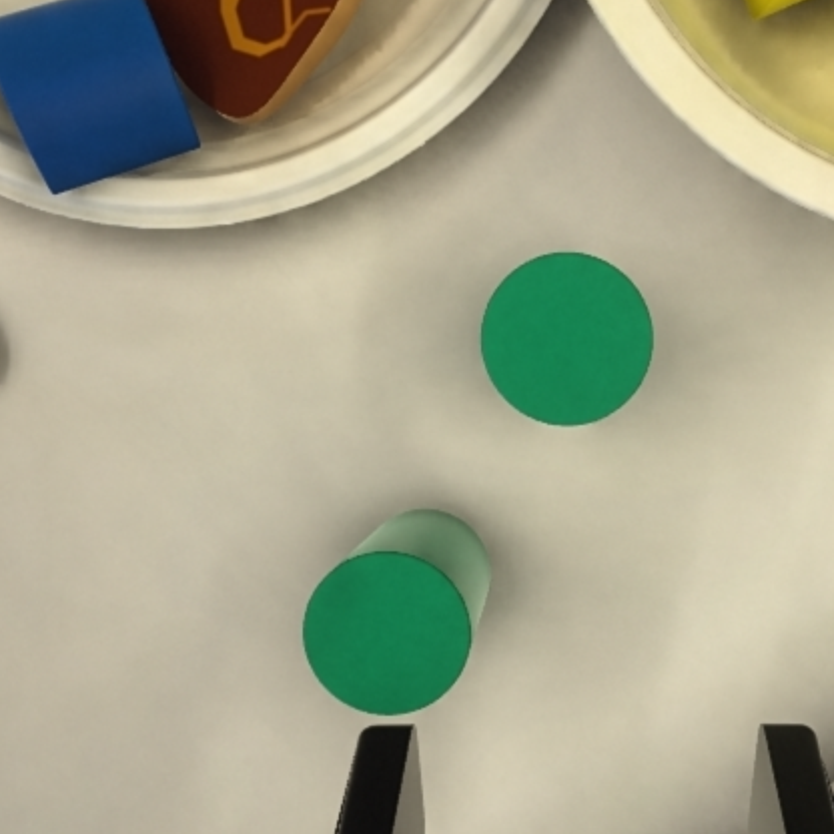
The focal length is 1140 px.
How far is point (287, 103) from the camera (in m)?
0.232
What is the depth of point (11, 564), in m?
0.248
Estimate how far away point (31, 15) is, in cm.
21.0
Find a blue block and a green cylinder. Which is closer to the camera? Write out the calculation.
Blue block: at (101, 107), depth ≈ 21.0 cm
Green cylinder: at (566, 339), depth ≈ 18.6 cm
Compare the depths: 18.6 < 21.0
Closer to the camera: green cylinder
